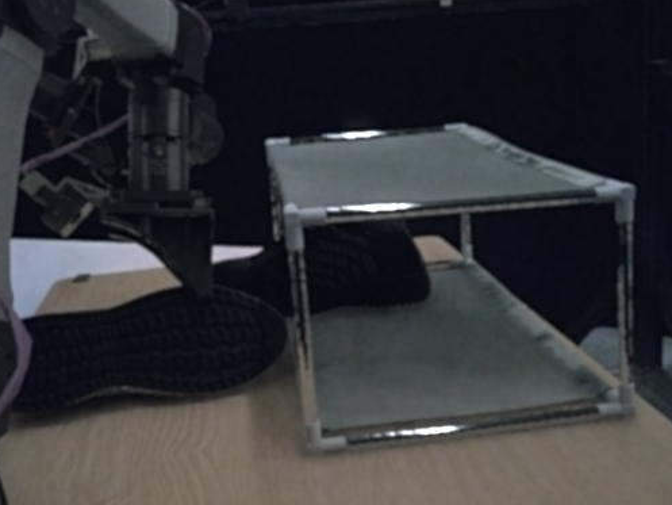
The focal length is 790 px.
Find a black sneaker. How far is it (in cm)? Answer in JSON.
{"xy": [183, 324], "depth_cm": 74.1}
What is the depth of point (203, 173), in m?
2.070
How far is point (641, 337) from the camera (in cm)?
206.8
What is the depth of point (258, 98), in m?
2.047
